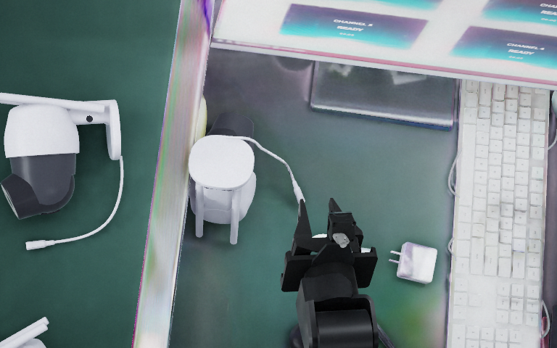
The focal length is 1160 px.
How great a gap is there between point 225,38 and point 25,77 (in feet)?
0.840

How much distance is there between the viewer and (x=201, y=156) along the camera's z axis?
56.45 inches

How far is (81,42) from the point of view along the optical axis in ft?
4.782

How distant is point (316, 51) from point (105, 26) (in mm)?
273

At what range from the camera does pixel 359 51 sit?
1503 mm

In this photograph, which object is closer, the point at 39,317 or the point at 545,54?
the point at 39,317

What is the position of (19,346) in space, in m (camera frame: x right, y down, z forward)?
(-0.287, 0.191, 1.295)

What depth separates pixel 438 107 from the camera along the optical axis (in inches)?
64.08

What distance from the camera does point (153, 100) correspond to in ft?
4.777

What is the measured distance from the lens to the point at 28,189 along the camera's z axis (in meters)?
1.344

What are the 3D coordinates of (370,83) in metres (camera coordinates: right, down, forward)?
(0.129, -0.126, 1.619)

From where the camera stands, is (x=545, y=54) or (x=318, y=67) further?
(x=318, y=67)

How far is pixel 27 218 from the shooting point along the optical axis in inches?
55.12

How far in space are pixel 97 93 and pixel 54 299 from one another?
26.1 centimetres

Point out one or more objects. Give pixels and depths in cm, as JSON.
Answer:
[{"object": "white block", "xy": [410, 264], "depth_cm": 156.0}, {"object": "white keyboard", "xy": [483, 237], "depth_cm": 159.2}]

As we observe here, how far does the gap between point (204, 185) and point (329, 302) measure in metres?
0.255

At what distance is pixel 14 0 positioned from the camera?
145.6cm

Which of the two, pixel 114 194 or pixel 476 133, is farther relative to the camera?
pixel 476 133
